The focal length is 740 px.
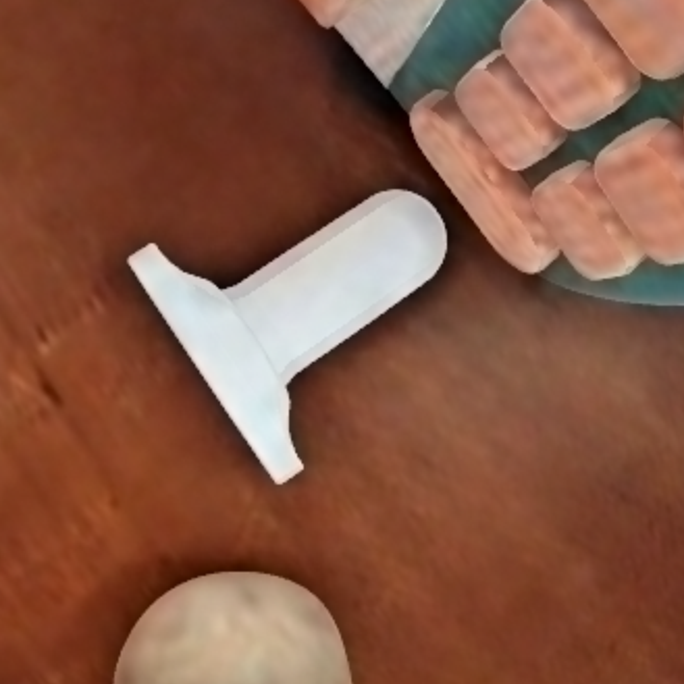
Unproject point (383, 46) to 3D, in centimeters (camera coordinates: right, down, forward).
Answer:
(0.9, -5.5, 13.2)

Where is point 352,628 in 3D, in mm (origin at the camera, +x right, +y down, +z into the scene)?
(4, 61, 151)

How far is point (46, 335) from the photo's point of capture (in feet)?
0.46

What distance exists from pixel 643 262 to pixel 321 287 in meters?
0.05

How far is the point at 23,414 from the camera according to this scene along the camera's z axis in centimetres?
14.1

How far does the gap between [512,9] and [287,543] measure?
4.28 inches

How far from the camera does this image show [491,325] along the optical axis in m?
0.16

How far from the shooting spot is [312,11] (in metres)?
0.12

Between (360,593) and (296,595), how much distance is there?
28mm

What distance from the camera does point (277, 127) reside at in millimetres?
149

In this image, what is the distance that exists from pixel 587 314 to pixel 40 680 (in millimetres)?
144

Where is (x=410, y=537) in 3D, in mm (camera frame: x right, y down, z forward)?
(15, 41, 153)

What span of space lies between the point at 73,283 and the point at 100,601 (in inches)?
2.63

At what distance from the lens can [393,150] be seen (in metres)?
0.15

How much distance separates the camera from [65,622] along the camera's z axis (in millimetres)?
142

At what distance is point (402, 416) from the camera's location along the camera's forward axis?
0.15 meters

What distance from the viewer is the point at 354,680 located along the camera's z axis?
151 millimetres
